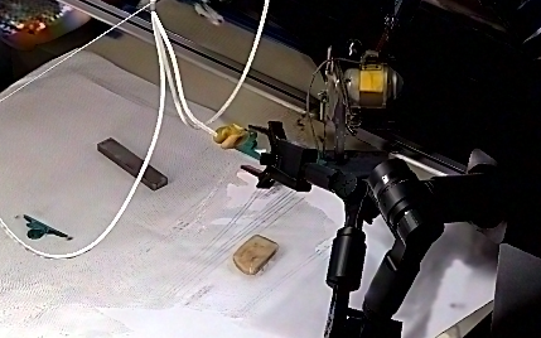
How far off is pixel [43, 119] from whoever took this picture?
roughly 4.81 meters
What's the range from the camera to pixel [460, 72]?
roughly 4.97 meters
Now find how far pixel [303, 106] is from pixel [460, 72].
roughly 0.46 meters
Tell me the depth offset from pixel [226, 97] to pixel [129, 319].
roughly -0.74 meters
